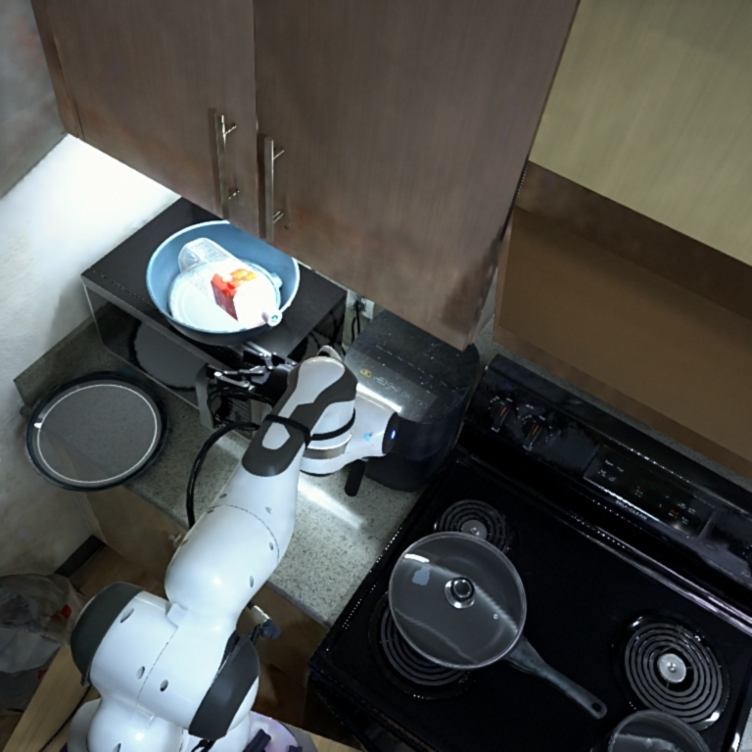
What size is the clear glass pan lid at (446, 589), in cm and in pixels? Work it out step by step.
Real size ≈ 26.5 cm
Edge pixels: (406, 549), (508, 651)
Size in the image = √((508 − 406)² + (651 − 549)²) = 144 px
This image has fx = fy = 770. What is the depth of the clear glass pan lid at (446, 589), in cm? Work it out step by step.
Distance = focal length × real size ÷ size in the image = 770 × 26.5 ÷ 144 = 141.7 cm
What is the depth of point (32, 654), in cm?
195.0
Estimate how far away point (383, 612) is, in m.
1.516
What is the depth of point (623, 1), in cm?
73.7
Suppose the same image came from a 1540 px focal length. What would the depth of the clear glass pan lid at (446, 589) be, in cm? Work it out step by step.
Distance = focal length × real size ÷ size in the image = 1540 × 26.5 ÷ 144 = 283.4 cm
